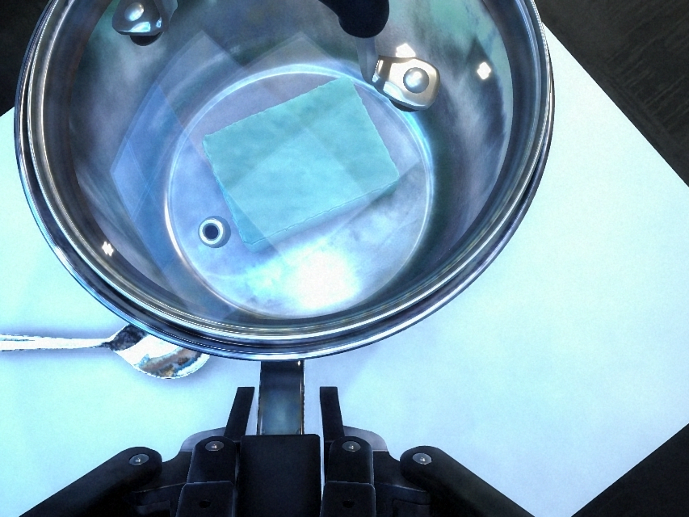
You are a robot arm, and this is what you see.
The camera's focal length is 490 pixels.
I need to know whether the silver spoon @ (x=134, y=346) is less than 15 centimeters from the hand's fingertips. yes
